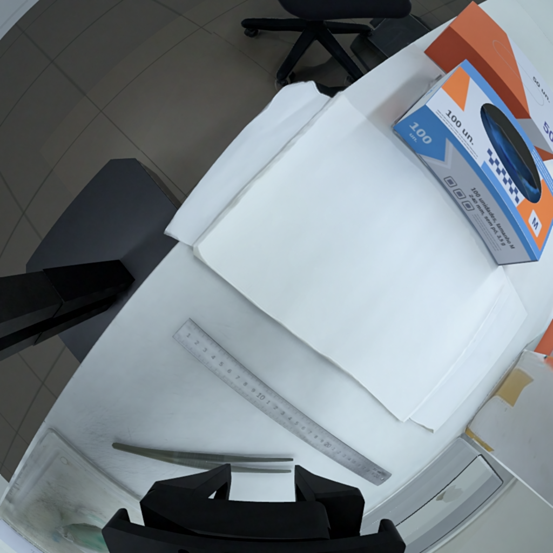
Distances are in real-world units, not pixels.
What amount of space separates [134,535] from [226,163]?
25.1cm

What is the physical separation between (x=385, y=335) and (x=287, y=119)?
8.68 inches

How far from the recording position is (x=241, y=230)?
231 millimetres

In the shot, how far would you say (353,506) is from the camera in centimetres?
8.4

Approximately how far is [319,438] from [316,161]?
0.901 feet

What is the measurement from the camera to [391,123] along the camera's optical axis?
23.5 centimetres

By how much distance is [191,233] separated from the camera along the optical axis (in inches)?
9.19

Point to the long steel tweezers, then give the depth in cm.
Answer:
(196, 459), 24.7 cm

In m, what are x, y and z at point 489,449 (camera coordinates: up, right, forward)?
(-0.212, 0.262, 0.233)

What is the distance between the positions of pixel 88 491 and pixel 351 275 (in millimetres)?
436

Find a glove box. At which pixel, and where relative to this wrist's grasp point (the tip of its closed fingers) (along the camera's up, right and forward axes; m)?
(496,211), offset (0.189, 0.221, 0.059)

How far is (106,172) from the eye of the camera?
0.714 m

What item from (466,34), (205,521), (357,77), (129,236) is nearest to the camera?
(205,521)

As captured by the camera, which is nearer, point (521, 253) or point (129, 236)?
point (521, 253)

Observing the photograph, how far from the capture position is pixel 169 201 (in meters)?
0.743

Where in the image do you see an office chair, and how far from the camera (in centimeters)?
(308, 14), 52.9 centimeters

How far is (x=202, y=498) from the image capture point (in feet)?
0.270

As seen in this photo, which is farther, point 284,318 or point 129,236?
point 129,236

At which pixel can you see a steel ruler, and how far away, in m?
(193, 341), 0.244 m

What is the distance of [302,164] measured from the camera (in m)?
0.230

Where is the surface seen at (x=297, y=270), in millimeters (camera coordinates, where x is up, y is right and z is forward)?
(5, 18, 239)
